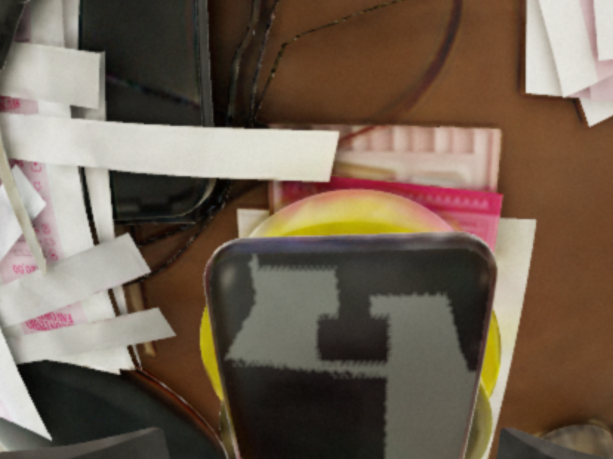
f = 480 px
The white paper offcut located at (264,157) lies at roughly 20.8 cm from the camera.
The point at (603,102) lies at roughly 19.0 cm from the camera.
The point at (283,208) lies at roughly 23.0 cm from the camera.
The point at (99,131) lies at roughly 20.0 cm from the camera.
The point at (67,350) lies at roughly 25.4 cm from the camera.
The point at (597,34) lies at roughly 17.1 cm from the camera.
